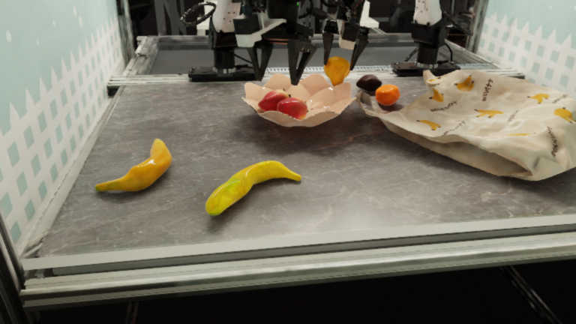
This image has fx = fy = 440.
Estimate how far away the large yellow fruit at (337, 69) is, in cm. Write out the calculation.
Physical size ≈ 6.2 cm
Edge pixels: (330, 57), (344, 79)
Size in the image = √((344 - 330)² + (79 - 57)²) = 26 px
Distance = focal length · physical size / size in the image = 440 · 6.2 / 26 = 104.9 cm
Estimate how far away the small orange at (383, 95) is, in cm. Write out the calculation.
Physical size ≈ 5.7 cm
Edge pixels: (375, 95), (399, 95)
Size in the image = 399 - 375 = 24 px
Distance = focal length · physical size / size in the image = 440 · 5.7 / 24 = 104.5 cm
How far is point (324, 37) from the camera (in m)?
1.012
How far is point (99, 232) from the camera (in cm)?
62.3
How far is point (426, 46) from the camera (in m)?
1.299
